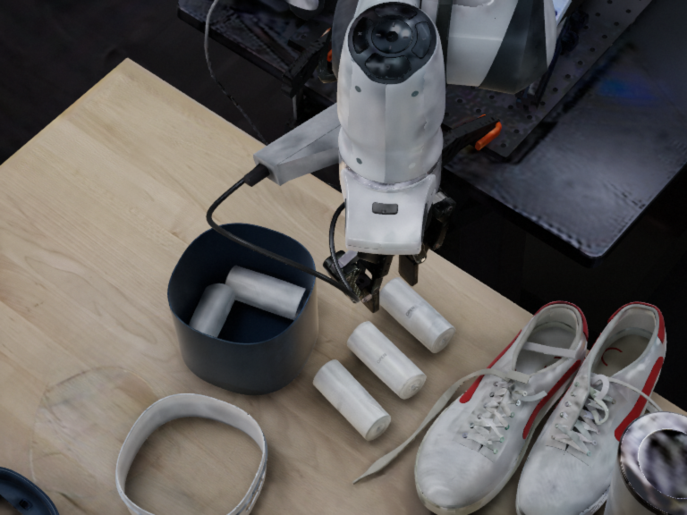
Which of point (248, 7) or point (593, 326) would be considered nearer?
point (248, 7)

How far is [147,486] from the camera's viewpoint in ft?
4.822

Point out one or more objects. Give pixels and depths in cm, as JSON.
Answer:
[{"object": "white ring", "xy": [196, 403], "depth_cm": 149.1}, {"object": "white cylinder", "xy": [271, 300], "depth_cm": 155.2}]

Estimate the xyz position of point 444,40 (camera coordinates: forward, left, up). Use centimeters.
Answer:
(128.4, -8.2, 17.7)

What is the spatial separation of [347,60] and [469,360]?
42.0 centimetres

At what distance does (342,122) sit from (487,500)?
39.2 cm

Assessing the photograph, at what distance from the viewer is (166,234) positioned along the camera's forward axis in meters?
1.637

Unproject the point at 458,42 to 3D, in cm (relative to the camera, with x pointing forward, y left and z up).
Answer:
(128.6, -9.4, 17.6)

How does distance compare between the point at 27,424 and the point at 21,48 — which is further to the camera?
the point at 21,48

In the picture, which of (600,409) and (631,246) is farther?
(631,246)

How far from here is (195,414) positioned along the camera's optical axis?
4.942ft

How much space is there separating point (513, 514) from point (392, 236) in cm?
31.2

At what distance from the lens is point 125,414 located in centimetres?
151.5

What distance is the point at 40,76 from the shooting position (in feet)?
9.598

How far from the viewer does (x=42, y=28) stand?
2.996 meters

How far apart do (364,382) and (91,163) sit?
40.4 cm

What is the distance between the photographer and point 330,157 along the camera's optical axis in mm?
1381

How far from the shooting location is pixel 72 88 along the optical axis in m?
2.906
